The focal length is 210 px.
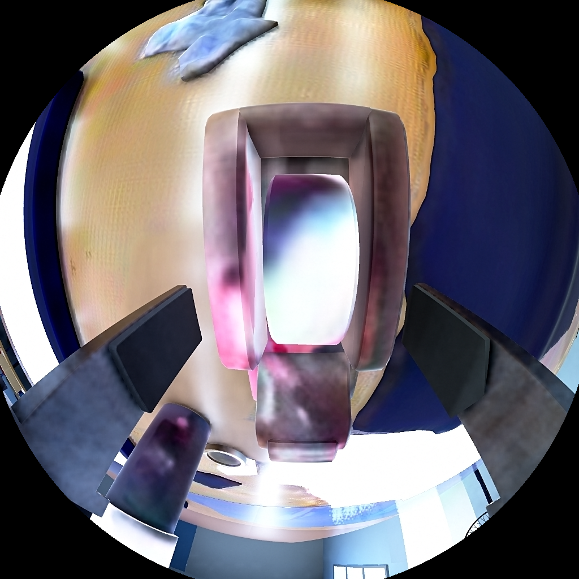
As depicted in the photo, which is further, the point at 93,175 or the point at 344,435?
the point at 93,175

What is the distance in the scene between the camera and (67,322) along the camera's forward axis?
0.425ft

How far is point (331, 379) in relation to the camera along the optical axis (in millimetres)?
89

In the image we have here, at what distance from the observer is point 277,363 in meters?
0.096

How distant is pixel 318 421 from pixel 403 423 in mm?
139

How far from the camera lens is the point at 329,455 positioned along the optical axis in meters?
0.069

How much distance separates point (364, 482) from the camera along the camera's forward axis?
0.693ft

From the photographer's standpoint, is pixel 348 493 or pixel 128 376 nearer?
pixel 128 376

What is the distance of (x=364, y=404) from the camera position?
14.4cm

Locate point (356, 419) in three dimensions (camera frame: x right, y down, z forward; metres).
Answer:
(0.056, 0.110, 0.147)

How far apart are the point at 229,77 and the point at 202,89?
18mm

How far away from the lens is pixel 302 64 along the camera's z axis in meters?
0.070

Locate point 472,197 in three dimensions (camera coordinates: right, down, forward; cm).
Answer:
(11.1, -5.6, 8.4)

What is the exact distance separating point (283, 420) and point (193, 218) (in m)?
0.111

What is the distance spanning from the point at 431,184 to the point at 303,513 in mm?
656

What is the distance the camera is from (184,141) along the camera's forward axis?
8.9cm

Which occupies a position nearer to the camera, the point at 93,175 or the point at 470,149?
the point at 470,149

